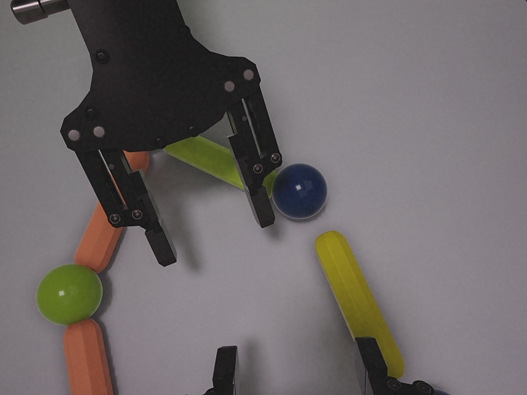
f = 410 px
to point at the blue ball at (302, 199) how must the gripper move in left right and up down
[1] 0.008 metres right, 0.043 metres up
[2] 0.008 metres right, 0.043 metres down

1

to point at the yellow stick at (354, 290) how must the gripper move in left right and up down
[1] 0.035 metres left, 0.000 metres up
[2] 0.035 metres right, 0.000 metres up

2

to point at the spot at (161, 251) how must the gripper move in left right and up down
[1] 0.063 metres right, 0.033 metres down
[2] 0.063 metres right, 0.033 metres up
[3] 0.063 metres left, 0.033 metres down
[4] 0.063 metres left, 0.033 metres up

4

